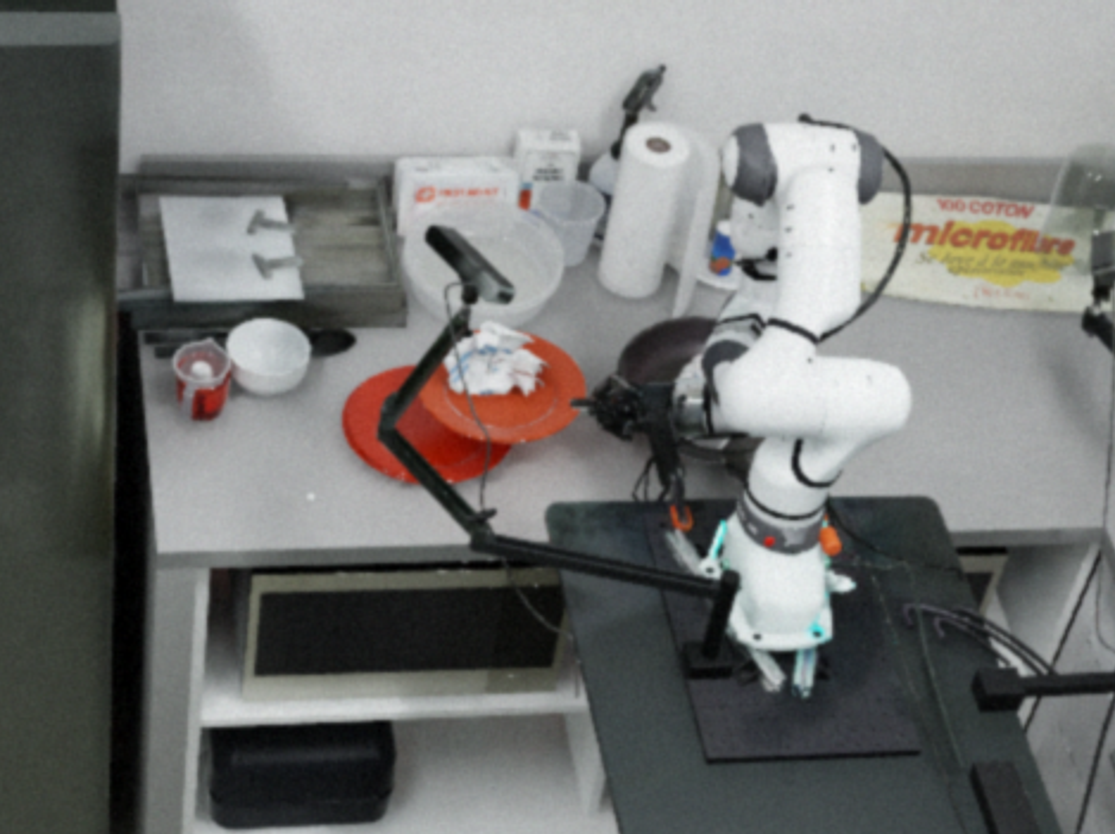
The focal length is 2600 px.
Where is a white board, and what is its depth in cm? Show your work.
Location: (219, 267)
Edge pixels: (166, 250), (292, 246)
Apparent span = sqrt((292 - 166)**2 + (250 - 246)**2) = 126 px
Physical span ~ 20.2 cm
Distance = focal length * physical span / apparent span = 2600 * 20.2 / 126 = 416.8 cm
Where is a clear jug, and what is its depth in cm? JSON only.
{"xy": [196, 350], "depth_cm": 398.8}
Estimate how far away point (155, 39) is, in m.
4.113
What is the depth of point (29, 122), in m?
3.277
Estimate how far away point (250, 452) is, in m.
3.974
